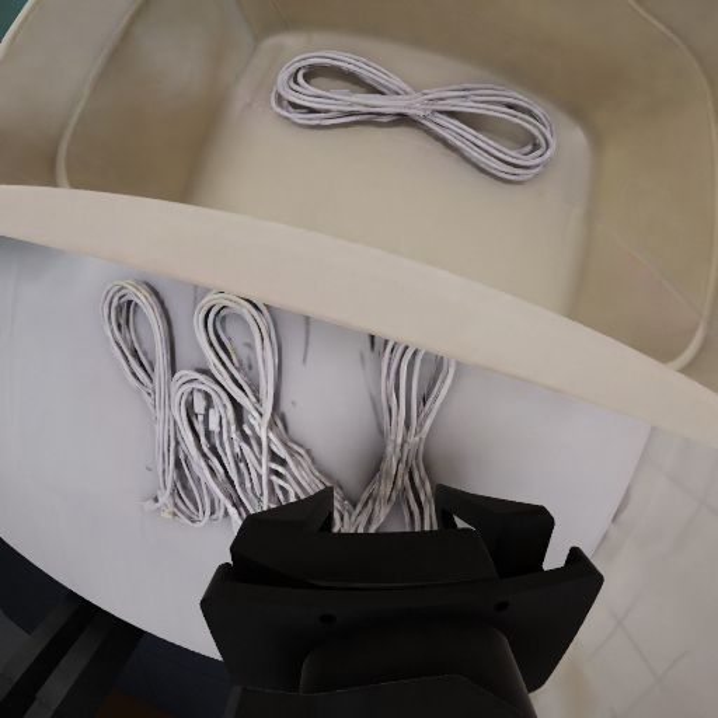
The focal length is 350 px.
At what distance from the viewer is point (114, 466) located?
9.33 inches

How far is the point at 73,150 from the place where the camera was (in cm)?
9.4

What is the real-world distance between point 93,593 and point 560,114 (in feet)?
2.18

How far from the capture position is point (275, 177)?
20.0 cm

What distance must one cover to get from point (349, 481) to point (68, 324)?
0.26 metres

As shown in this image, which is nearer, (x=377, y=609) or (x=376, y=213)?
(x=377, y=609)

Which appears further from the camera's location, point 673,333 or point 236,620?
point 673,333

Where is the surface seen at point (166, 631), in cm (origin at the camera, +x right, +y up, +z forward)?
(-21.9, -31.0, 27.2)

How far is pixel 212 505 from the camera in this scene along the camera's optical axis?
23.9 centimetres

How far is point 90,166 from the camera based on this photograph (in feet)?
0.35

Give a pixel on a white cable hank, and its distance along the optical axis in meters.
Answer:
(159, 398), 0.212 meters

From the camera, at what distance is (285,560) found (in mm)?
80

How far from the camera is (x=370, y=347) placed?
21.9 cm

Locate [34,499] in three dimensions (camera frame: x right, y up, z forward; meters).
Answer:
(-0.361, -0.157, 0.249)

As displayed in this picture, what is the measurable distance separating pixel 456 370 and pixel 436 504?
0.296 feet

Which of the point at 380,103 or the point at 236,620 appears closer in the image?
the point at 236,620

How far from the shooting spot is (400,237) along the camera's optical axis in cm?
20.5

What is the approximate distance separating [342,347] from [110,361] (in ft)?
0.59
